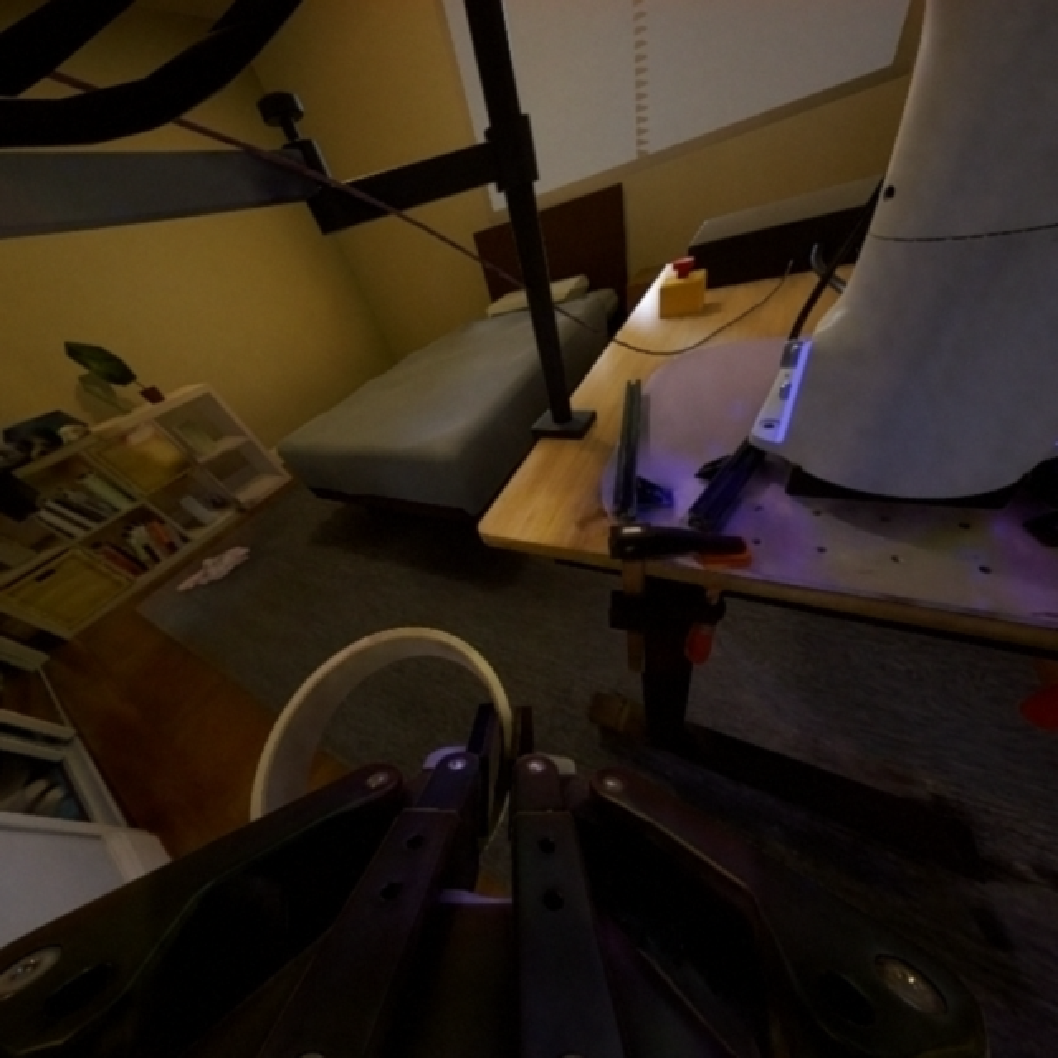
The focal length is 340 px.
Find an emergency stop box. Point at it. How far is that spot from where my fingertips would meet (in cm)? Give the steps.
Where the fingertips would meet: at (506, 734), depth ~ 13.0 cm
Emergency stop box: at (683, 300), depth ~ 68.2 cm
Ahead = object depth - fingertip depth = 68.2 - 13.0 = 55.2 cm
Right of the fingertips ~ 31.8 cm
Down from the fingertips ~ -53.7 cm
Distance = sqrt(ahead**2 + right**2 + down**2) = sqrt(55.2**2 + 31.8**2 + (-53.7)**2) = 83.3 cm
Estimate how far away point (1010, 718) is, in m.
0.73
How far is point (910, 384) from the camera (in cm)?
20.3
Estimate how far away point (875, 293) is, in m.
0.20
